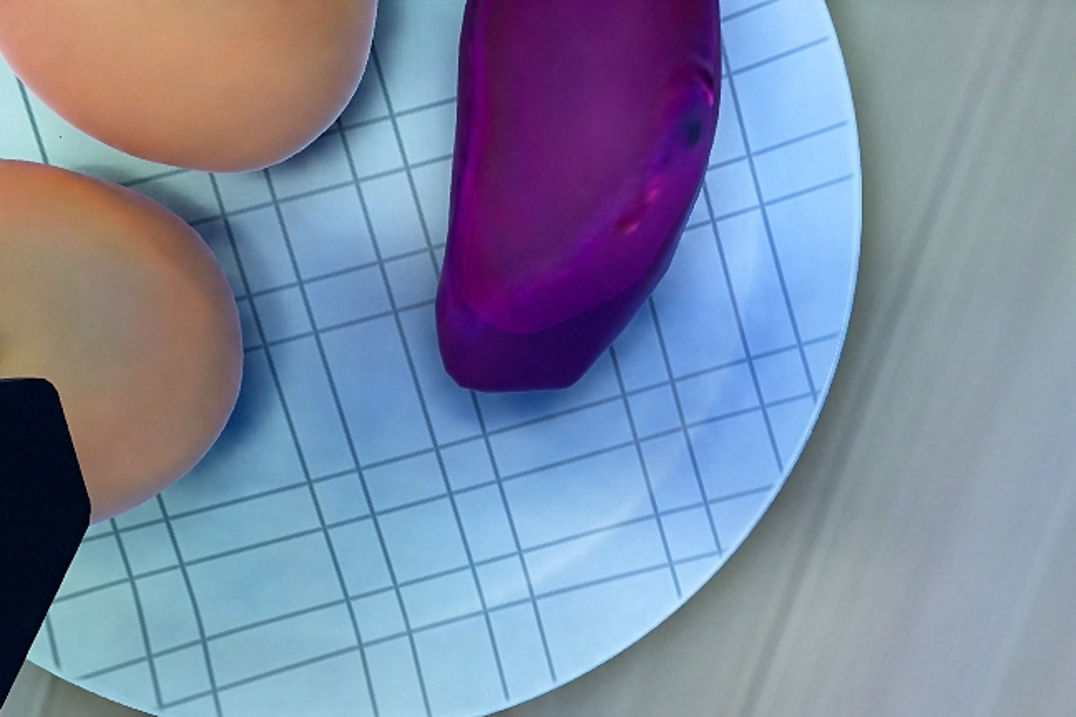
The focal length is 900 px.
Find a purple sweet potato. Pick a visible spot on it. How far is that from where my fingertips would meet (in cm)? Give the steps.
Where the fingertips would meet: pixel (592, 446), depth ~ 7.8 cm
Purple sweet potato: pixel (610, 176), depth ~ 17.0 cm
Forward = object depth - fingertip depth = 17.0 - 7.8 = 9.2 cm
Right of the fingertips ~ 0.1 cm
Down from the fingertips ~ -4.2 cm
Distance = sqrt(forward**2 + right**2 + down**2) = sqrt(9.2**2 + 0.1**2 + (-4.2)**2) = 10.1 cm
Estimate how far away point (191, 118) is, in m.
0.166
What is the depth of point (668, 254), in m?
0.187
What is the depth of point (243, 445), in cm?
21.8
